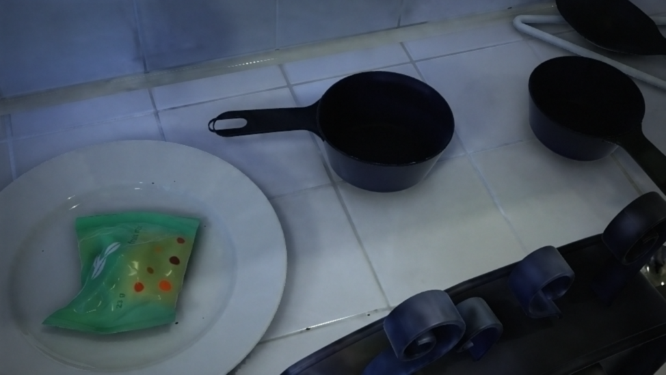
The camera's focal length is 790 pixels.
depth from camera for the spot at pixel x=133, y=113
(Unit: m) Number only.
0.627

depth from camera for the green packet @ x=111, y=254
(Unit: m) Number only.
0.500

depth from camera for the white hanger @ x=577, y=50
(Unit: m) Number only.
0.700

